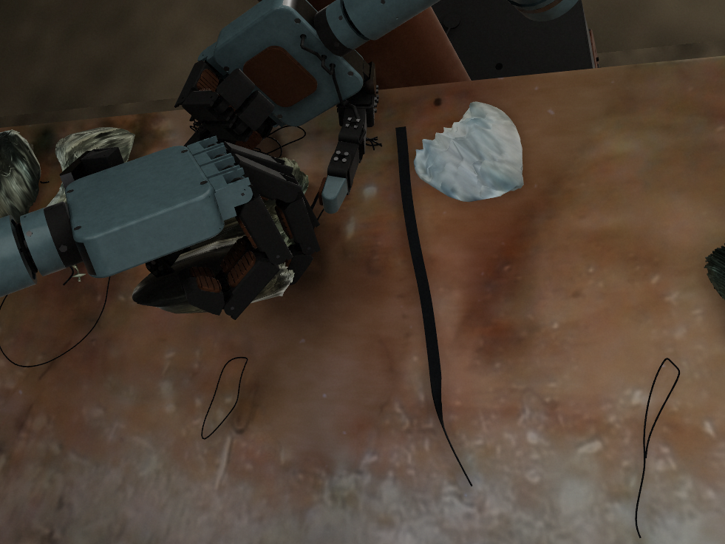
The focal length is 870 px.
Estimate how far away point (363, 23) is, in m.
0.68
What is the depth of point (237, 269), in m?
0.58
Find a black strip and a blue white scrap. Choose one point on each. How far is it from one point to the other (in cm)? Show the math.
Black strip: at (436, 365), depth ≈ 72.8 cm
Blue white scrap: at (477, 141), depth ≈ 76.2 cm
Offset in the image plane ≈ 19.3 cm
Depth offset = 76.2 - 72.8 = 3.4 cm
Straight-line distance = √(offset in the image plane² + depth offset²) = √(19.3² + 3.4²) = 19.6 cm
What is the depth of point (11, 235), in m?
0.54
